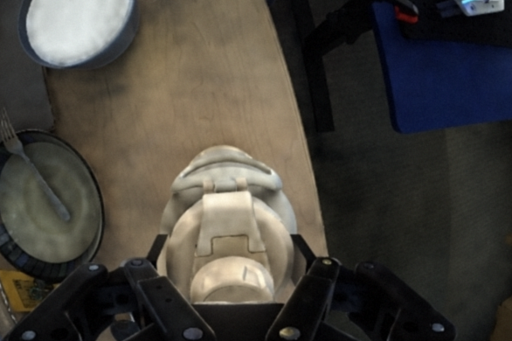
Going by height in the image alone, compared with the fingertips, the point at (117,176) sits higher.
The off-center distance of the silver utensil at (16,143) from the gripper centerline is 25.8 centimeters to the left.
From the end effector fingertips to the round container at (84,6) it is 30.7 centimeters.
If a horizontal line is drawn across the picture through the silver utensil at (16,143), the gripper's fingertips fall below it.
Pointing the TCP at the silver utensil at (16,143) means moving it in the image up.
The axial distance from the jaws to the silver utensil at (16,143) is 15.1 centimeters.
